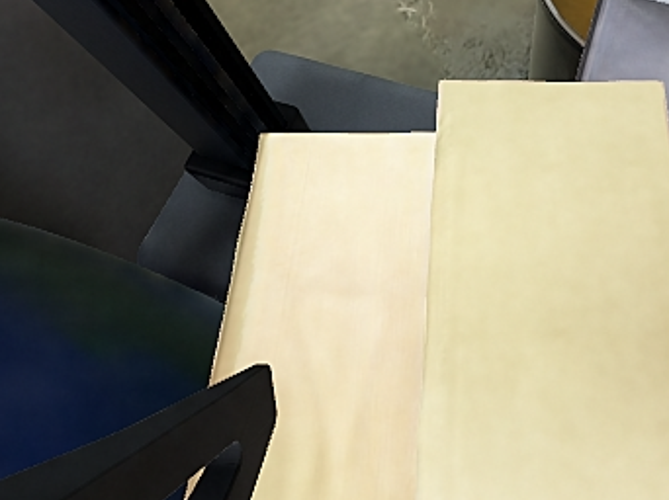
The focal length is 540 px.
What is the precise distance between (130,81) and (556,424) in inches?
27.93

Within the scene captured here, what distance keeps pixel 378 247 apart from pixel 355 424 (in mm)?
61

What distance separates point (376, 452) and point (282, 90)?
3.046 feet

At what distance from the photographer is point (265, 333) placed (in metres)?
0.209

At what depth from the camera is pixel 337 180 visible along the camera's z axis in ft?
0.720

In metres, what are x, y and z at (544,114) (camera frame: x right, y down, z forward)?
(0.068, -0.044, 0.157)

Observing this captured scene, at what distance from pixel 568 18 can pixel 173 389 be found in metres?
0.718

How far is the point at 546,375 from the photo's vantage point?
13.6 cm

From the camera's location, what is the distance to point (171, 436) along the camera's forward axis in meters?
0.091

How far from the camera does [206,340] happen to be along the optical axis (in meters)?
0.461

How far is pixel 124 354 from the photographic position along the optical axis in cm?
36.7

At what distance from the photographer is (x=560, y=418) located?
0.435 ft

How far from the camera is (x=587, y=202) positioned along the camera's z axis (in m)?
0.146

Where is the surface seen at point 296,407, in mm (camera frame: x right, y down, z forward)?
(-7, 50, 198)

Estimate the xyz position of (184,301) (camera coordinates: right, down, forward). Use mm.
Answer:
(-106, 35, 502)

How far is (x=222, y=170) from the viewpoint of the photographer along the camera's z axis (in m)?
0.910
